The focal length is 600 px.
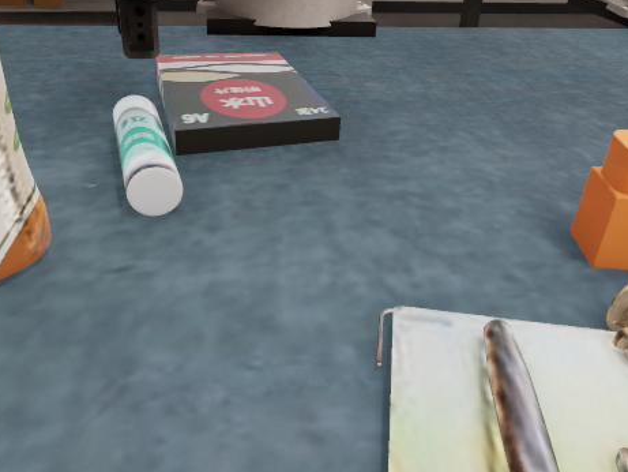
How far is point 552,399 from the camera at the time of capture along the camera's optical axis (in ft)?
0.626

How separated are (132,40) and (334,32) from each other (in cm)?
28.7

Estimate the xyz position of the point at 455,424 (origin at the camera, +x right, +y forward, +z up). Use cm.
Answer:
(4.2, 18.0, -5.6)

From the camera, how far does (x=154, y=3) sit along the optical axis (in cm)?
36.2

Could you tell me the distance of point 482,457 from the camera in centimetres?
17.1

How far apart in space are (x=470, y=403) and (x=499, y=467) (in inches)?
0.91

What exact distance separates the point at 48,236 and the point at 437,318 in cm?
16.4

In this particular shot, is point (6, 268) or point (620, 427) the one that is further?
point (6, 268)

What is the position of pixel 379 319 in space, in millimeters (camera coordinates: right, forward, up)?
(25, 226, -31)

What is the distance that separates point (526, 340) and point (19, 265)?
19.5 centimetres

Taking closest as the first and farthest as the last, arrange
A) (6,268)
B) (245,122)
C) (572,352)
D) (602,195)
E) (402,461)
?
(402,461)
(572,352)
(6,268)
(602,195)
(245,122)

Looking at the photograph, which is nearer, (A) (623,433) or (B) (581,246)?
(A) (623,433)

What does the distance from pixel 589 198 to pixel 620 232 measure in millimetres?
24

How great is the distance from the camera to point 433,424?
18.0 centimetres

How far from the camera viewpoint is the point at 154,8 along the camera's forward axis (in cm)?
36.3

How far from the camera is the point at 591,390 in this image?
195 mm

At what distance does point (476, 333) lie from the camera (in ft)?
0.708

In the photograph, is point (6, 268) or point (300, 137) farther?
point (300, 137)

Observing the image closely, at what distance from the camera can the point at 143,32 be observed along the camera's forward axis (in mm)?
362

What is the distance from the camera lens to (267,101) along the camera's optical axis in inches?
15.15

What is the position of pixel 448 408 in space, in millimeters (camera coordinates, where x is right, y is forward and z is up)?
(41, 185, -53)

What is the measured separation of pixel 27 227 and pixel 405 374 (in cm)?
15.5

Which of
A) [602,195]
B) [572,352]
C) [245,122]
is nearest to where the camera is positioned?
[572,352]
